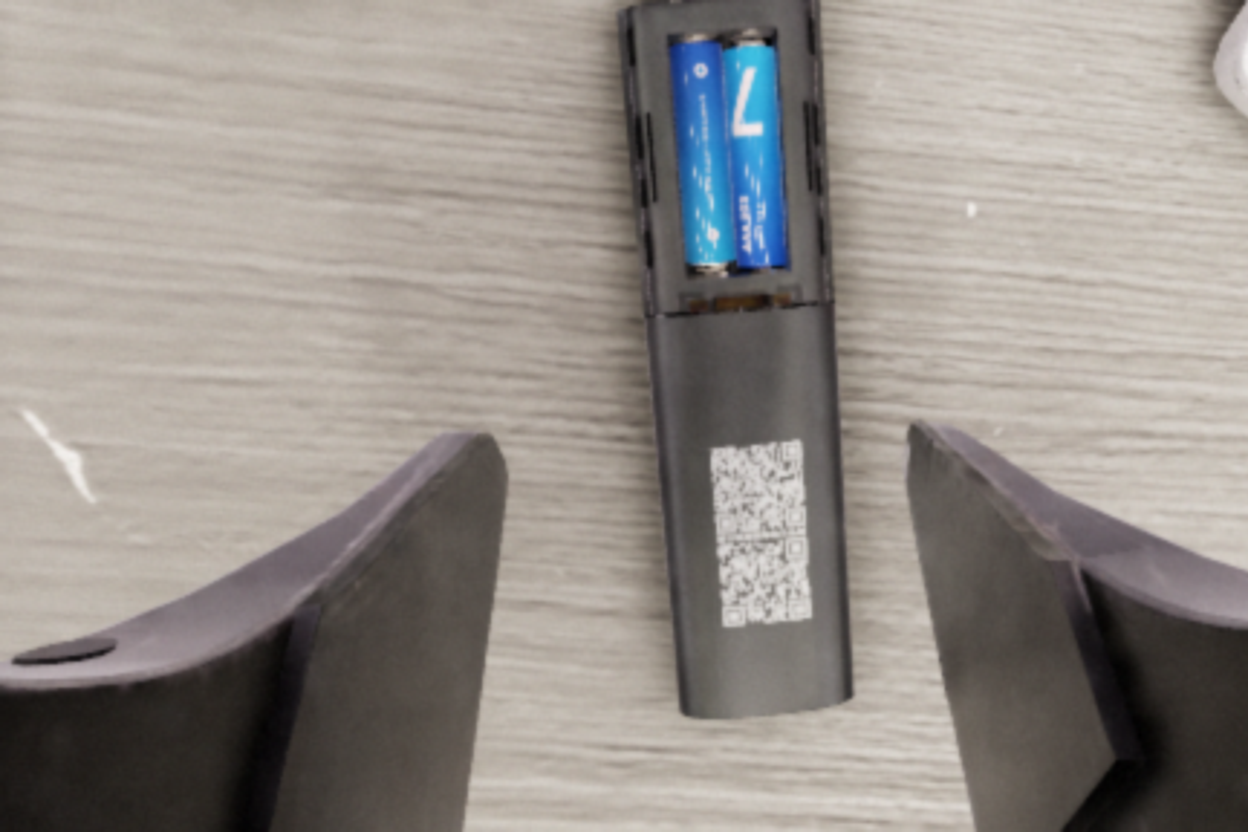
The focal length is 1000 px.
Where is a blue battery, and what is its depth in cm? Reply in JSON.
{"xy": [709, 209], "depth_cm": 19.9}
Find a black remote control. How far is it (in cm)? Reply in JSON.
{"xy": [732, 642], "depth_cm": 21.7}
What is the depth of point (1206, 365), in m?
0.23
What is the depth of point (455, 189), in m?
0.21
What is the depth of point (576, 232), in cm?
21.1
